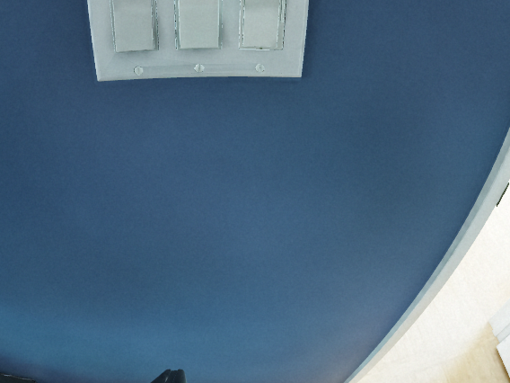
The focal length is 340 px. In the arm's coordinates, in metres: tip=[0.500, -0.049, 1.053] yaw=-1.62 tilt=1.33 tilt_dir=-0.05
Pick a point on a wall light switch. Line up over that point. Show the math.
Wall light switch: at (295, 0)
Where the gripper would land: below the picture
Gap right in the picture ≈ 0.073 m
Gap up in the picture ≈ 0.208 m
Picture right, in the arm's axes = (cos(yaw), sin(yaw)) = (cos(-1.62), sin(-1.62)) = (-0.049, -0.999)
Picture up, in the arm's axes = (-sin(yaw), cos(yaw)) = (0.999, -0.049)
Move = gap right × picture right + gap up × picture up = 0.073 × (-0.049, -0.999) + 0.208 × (0.999, -0.049) = (0.204, -0.083) m
New position = tip + move = (0.500, -0.049) + (0.204, -0.083) = (0.704, -0.132) m
Distance to move = √(0.204² + (-0.083)²) = 0.220 m
Lined up to begin with (within 0.02 m)? 0.220 ≥ 0.02, so no
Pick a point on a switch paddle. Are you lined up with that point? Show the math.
Switch paddle: at (126, 9)
Where the gripper would land: below the picture
Gap right in the picture ≈ -0.048 m
Gap up in the picture ≈ 0.200 m
Picture right, in the arm's axes = (cos(yaw), sin(yaw)) = (cos(-1.62), sin(-1.62)) = (-0.049, -0.999)
Picture up, in the arm's axes = (-sin(yaw), cos(yaw)) = (0.999, -0.049)
Move = gap right × picture right + gap up × picture up = -0.048 × (-0.049, -0.999) + 0.200 × (0.999, -0.049) = (0.202, 0.038) m
New position = tip + move = (0.500, -0.049) + (0.202, 0.038) = (0.702, -0.011) m
Distance to move = √(0.202² + 0.038²) = 0.206 m
Lined up (within 0.02 m)? 0.206 ≥ 0.02, so no
